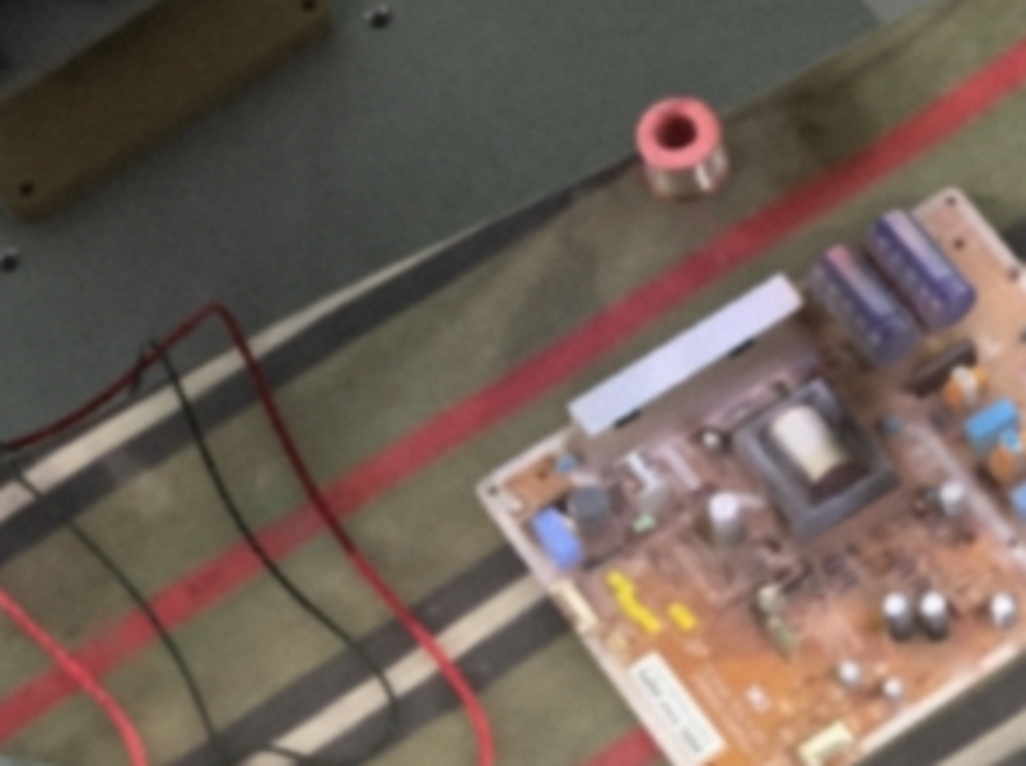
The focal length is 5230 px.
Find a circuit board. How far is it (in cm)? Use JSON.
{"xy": [940, 438], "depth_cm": 174.6}
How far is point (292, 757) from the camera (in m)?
1.716
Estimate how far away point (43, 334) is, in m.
2.245
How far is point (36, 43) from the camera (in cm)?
226.0
